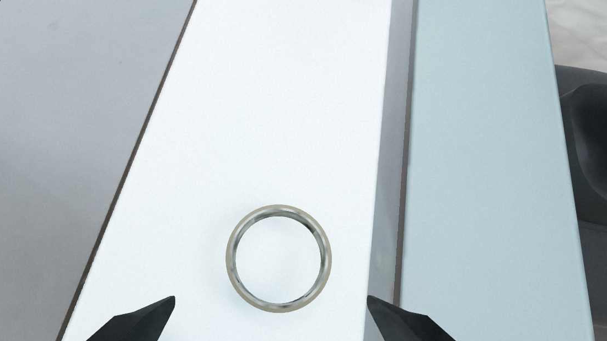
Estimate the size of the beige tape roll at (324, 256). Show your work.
Actual size ≈ 8.4 cm
Opposite edges: (278, 204), (278, 312)
Apparent size = 312 - 204 = 108 px
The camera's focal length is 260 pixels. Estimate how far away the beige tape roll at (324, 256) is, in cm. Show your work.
Distance = focal length × actual size / apparent size = 260 × 8.4 / 108 = 20.2 cm
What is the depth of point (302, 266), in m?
0.225
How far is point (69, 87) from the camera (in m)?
0.285
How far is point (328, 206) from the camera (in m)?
0.241
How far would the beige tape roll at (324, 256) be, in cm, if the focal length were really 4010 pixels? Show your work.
Distance = focal length × actual size / apparent size = 4010 × 8.4 / 108 = 311.9 cm
